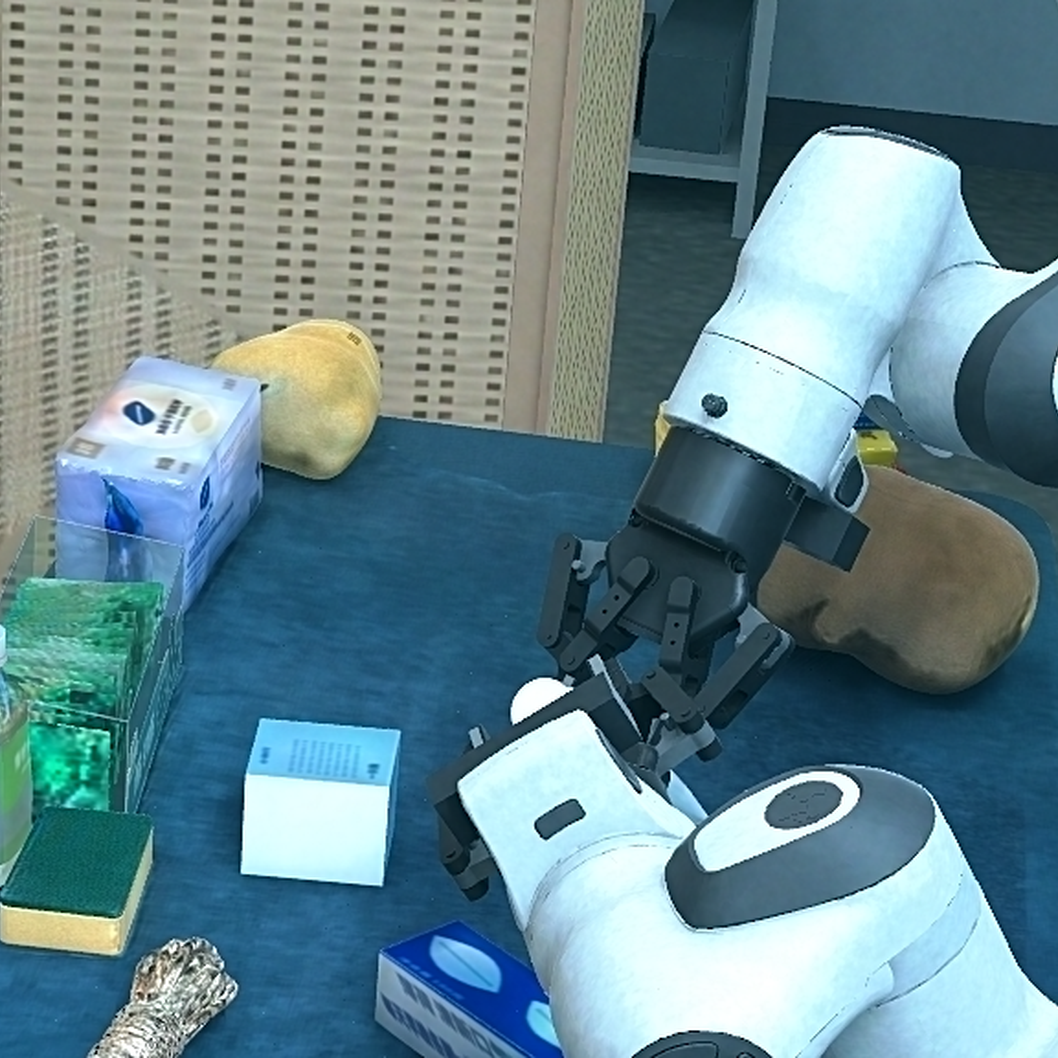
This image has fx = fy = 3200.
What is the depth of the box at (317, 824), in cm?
194.9
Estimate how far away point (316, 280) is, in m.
2.645
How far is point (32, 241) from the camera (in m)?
2.627
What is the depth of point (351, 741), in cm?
190.0
